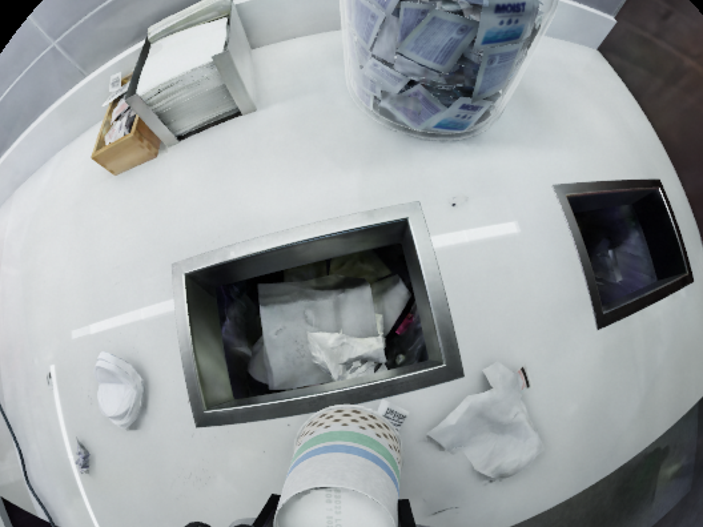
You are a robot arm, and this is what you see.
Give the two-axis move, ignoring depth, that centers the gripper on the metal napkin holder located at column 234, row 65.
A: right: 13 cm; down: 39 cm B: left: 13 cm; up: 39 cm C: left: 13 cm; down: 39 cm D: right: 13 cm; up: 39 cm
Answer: B
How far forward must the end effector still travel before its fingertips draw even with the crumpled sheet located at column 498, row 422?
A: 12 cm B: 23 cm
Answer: A
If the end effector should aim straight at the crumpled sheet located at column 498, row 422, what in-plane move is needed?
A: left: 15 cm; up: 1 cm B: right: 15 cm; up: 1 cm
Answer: B
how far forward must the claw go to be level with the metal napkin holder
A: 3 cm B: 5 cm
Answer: B
